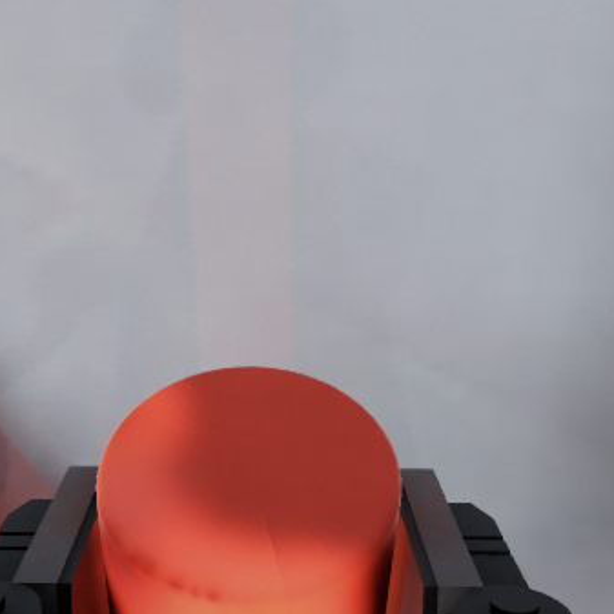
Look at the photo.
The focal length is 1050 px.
<question>Tell me how far it is between the red candle at pixel (241, 521) and the point at (93, 323).</question>
<answer>about 6.3 inches</answer>
<question>How much extra distance from the camera does the point at (248, 126) have compared with the point at (563, 613)?</question>
<answer>about 5.3 inches</answer>
<question>What's the straight distance from the point at (563, 613) over to the point at (543, 206)?</question>
<answer>about 6.6 inches</answer>
<question>Which has more distance from the camera: the point at (392, 403) or the red candle at pixel (241, 521)?</question>
<answer>the point at (392, 403)</answer>
<question>Order the point at (543, 206) and the point at (359, 441) by distance to the camera: which is closest?</question>
<answer>the point at (359, 441)</answer>
